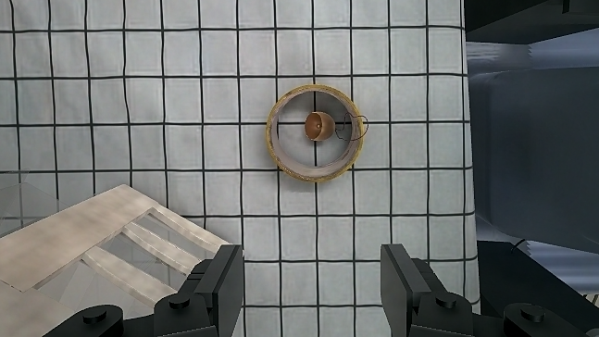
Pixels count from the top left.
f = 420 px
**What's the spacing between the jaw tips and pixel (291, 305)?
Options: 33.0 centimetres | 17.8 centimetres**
33.0 centimetres

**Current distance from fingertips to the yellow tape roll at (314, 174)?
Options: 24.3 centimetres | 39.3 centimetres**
24.3 centimetres

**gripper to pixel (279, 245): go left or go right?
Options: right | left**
left

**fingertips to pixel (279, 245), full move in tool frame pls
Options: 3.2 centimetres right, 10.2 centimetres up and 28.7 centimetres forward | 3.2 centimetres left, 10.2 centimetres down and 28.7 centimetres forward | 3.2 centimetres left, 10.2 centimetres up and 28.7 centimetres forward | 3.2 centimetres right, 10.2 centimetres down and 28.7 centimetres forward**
3.2 centimetres left, 10.2 centimetres down and 28.7 centimetres forward

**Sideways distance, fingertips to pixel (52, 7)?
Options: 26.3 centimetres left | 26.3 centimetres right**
26.3 centimetres left

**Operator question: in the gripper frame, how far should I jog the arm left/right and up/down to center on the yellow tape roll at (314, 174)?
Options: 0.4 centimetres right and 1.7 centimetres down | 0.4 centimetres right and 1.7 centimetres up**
0.4 centimetres right and 1.7 centimetres down

